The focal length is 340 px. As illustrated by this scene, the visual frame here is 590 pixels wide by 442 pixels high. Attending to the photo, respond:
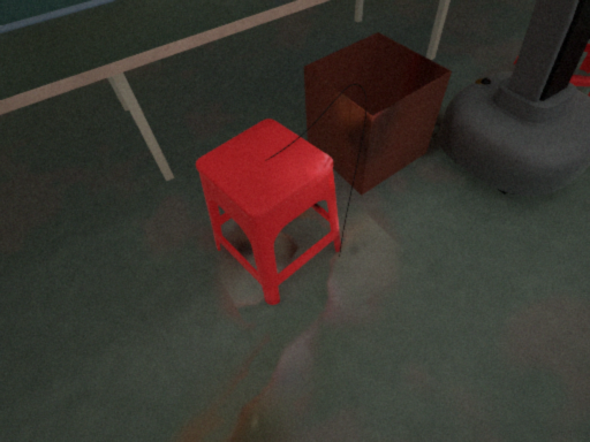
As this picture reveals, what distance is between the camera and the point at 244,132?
1076 mm

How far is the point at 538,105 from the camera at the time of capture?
123.8 cm

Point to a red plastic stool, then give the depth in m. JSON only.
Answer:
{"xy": [222, 173], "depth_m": 0.973}

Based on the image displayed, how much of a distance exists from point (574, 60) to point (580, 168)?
38.2 cm

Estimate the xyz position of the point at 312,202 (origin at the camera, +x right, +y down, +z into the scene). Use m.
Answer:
(0.053, -0.056, 1.006)

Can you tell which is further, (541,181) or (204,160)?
(541,181)

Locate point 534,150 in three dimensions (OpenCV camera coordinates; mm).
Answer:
(856, -254, 1221)

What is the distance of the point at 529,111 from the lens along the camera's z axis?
1.261 m

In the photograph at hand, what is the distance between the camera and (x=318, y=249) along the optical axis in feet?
3.931

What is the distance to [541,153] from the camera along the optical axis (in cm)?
121.4

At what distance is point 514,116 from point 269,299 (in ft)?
3.797

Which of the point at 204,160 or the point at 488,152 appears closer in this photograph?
the point at 204,160

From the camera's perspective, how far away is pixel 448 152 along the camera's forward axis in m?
1.482

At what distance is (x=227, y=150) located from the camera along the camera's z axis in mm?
1032

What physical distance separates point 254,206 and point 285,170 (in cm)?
14.9

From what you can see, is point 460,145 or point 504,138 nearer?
point 504,138

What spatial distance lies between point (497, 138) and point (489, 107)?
0.170m

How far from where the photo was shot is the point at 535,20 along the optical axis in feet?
3.678
